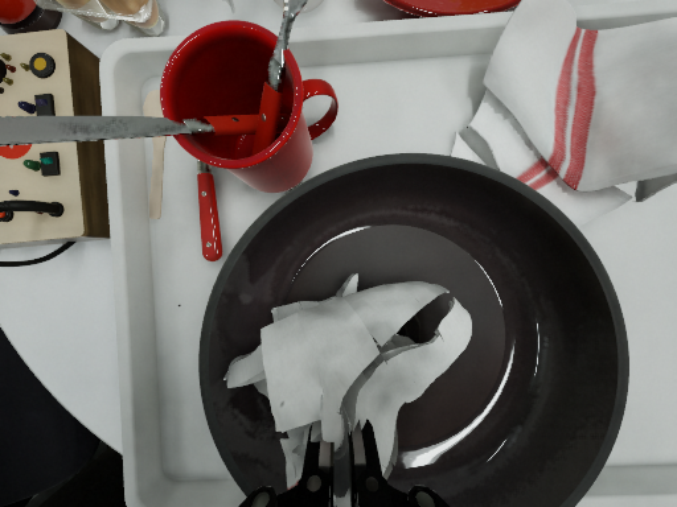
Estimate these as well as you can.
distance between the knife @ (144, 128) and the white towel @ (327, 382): 7.0 in
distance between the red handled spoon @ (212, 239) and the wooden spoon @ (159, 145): 4.6 in
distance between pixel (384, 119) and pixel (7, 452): 43.4 in
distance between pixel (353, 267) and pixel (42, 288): 13.2 in
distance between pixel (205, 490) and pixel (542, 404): 12.9 in
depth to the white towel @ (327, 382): 4.4 in
